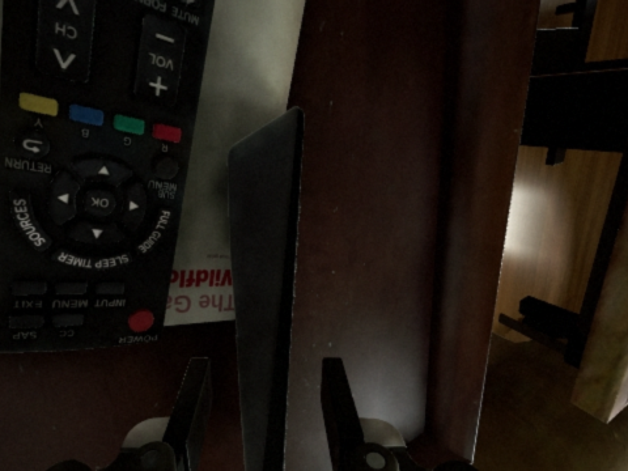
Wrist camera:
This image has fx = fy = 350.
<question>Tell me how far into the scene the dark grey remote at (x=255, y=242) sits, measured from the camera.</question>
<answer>Approximately 11.8 cm.</answer>
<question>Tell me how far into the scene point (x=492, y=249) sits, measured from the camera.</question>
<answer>Approximately 23.5 cm.</answer>
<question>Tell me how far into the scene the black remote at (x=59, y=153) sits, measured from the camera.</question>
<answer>Approximately 8.6 cm.</answer>
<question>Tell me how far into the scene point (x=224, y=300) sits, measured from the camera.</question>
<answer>Approximately 15.5 cm.</answer>
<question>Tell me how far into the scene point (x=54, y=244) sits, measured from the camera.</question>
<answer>Approximately 9.1 cm.</answer>
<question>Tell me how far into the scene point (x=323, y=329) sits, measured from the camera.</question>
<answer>Approximately 20.9 cm.</answer>
